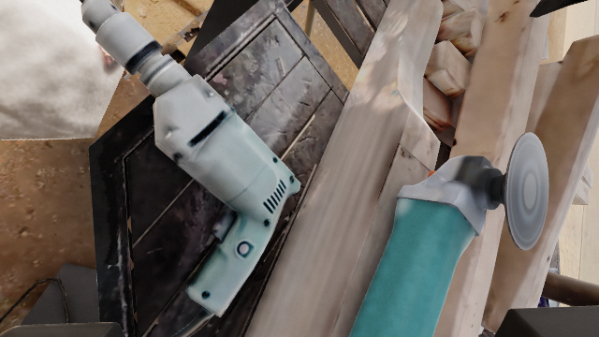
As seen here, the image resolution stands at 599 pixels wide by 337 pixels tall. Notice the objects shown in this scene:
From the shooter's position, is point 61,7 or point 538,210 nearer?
point 538,210

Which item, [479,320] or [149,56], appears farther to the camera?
[479,320]

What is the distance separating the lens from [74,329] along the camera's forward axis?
0.141 feet

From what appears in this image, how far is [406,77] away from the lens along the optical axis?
39.6cm

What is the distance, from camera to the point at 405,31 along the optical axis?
1.392 ft

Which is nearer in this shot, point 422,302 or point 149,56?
point 422,302

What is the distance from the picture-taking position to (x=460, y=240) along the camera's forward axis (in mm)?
248

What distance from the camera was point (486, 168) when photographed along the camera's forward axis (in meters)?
0.251

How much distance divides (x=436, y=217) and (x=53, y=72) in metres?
0.796

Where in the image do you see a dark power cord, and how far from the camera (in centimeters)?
(67, 315), 52.0 centimeters

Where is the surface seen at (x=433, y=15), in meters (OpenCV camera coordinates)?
(0.243, -0.276, 0.475)

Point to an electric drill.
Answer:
(191, 136)

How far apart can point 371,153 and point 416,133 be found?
0.195ft

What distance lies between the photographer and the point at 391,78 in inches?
15.16

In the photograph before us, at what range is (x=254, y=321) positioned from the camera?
355mm

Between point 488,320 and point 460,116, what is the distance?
41.2 centimetres

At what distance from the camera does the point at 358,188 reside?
0.322 m

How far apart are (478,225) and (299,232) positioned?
0.709 feet

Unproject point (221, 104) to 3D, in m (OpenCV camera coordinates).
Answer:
(-0.083, -0.068, 0.278)
